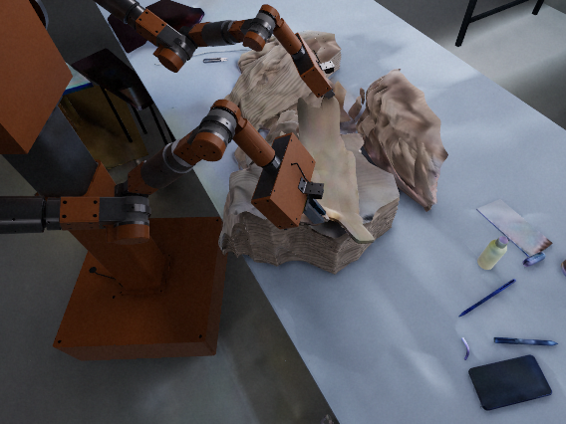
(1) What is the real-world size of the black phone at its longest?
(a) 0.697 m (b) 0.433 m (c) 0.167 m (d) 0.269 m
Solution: c
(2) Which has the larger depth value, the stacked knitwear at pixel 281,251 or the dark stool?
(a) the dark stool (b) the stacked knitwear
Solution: a
